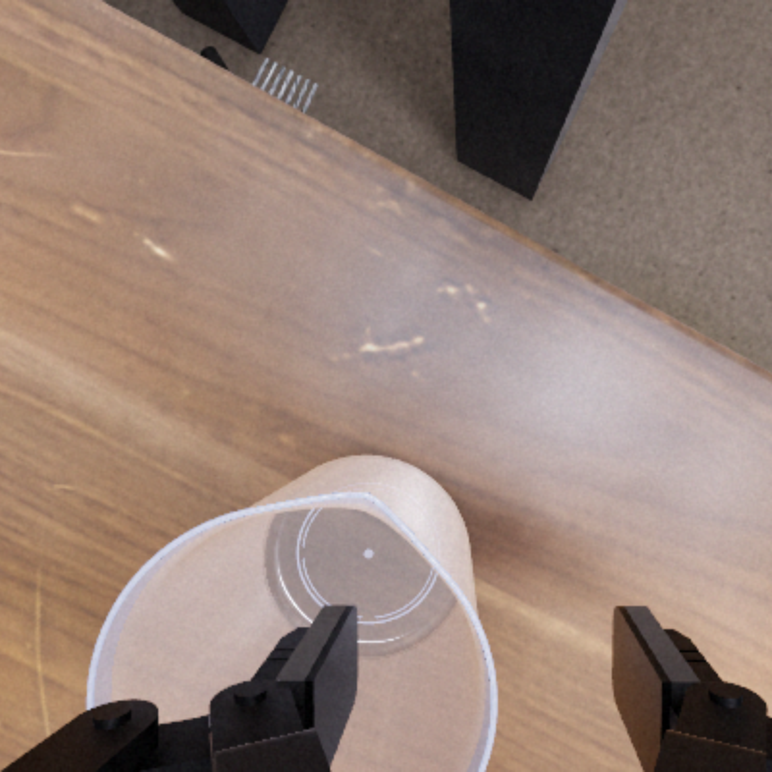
<question>Relative to the gripper, how far over to the left or right is the surface at [147, 473]?</question>
<answer>Left: 11 cm.</answer>
<question>Relative to the gripper, how far over to the left or right is the surface at [45, 520]?</question>
<answer>Left: 15 cm.</answer>
<question>Relative to the gripper, how far over to the left or right is the surface at [585, 332]?</question>
<answer>Right: 3 cm.</answer>
<question>vertical offset of the surface at [147, 473] from the tool axis in the end effector's frame?</question>
<answer>Up: 3 cm.</answer>
<question>How far ahead of your fingertips is the surface at [147, 473], counting only the way the gripper faces?</question>
<answer>7 cm.</answer>
<question>what is distance of the surface at [45, 520] to the camera</question>
<answer>21 cm.</answer>
